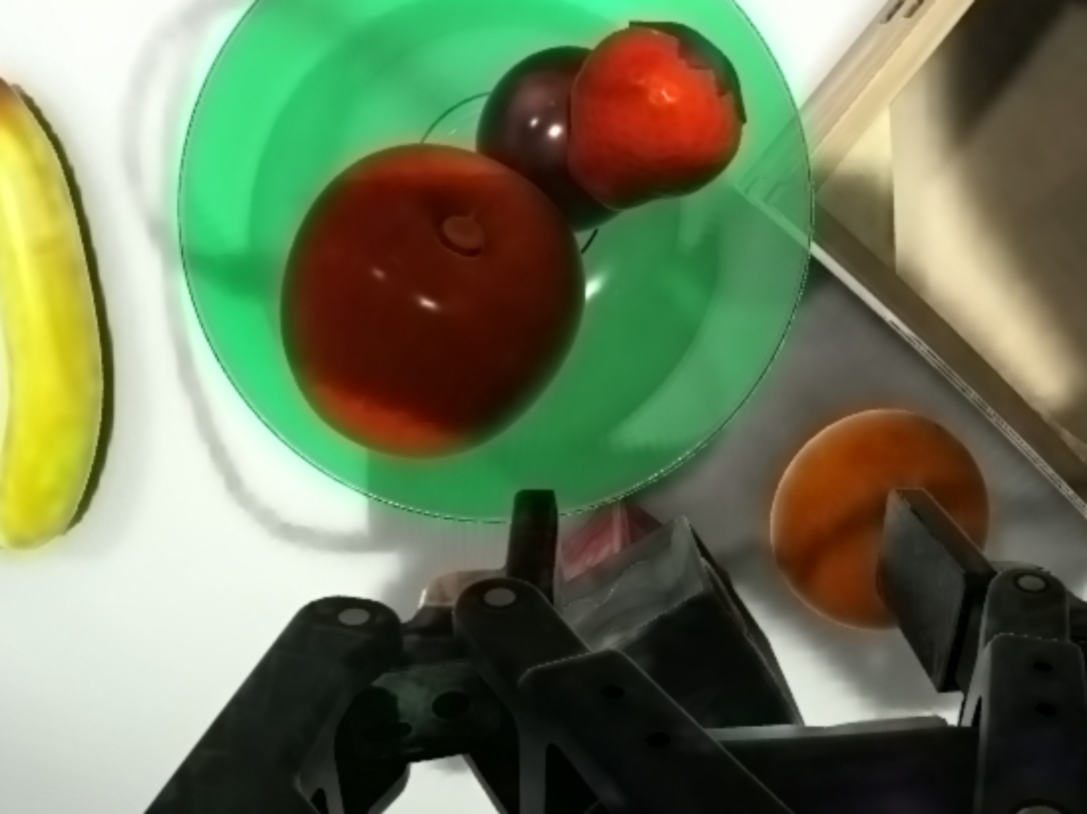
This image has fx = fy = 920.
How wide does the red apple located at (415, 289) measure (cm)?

6.9 centimetres

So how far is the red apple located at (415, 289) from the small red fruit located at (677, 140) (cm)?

6.7 centimetres

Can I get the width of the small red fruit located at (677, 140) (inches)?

1.6 inches

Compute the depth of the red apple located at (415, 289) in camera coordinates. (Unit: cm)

19.1 centimetres

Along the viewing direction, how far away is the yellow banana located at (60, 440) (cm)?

28.3 centimetres

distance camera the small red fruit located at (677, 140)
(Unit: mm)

198 millimetres

